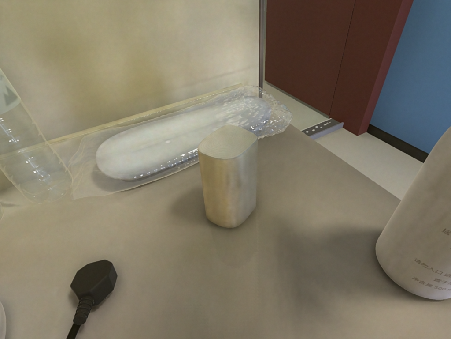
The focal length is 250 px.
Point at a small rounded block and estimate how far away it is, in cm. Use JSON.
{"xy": [232, 155], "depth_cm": 21.5}
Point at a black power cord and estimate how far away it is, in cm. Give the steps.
Pixel: (104, 278)
Edges: (70, 285), (95, 305)
Size in the image = sqrt((95 - 70)^2 + (305 - 285)^2) = 32 px
Real size ≈ 2.9 cm
Distance = focal length * real size / size in the image = 250 * 2.9 / 32 = 22.7 cm
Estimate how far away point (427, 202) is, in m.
0.168
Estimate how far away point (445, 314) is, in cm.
20.1
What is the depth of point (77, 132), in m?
0.373
